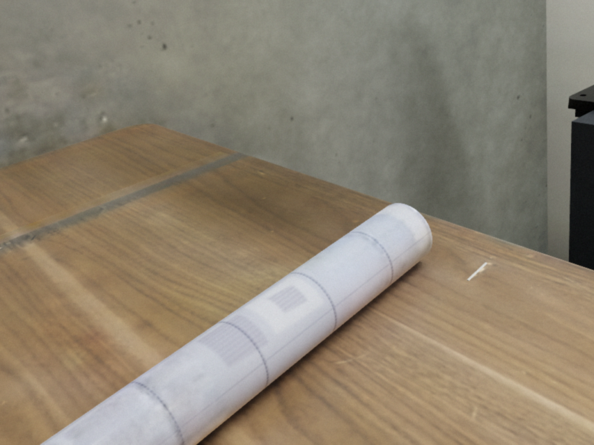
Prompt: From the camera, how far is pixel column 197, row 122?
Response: Pixel column 197, row 122 is at a depth of 872 millimetres.

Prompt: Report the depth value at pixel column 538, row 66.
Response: From where the picture was taken, pixel column 538, row 66 is about 1262 millimetres away.

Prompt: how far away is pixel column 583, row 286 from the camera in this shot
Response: Pixel column 583, row 286 lies at roughly 366 millimetres from the camera.

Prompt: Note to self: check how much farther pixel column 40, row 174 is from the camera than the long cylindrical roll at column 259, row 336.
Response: With the long cylindrical roll at column 259, row 336 set to zero depth, pixel column 40, row 174 sits at 384 millimetres.

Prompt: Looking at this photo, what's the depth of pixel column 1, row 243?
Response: The z-distance from the camera to pixel column 1, row 243 is 549 millimetres.

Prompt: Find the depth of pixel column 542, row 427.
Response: The camera is separated from pixel column 542, row 427 by 279 millimetres.

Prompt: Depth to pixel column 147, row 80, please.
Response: Measured from the camera, pixel column 147, row 80 is 819 millimetres away.

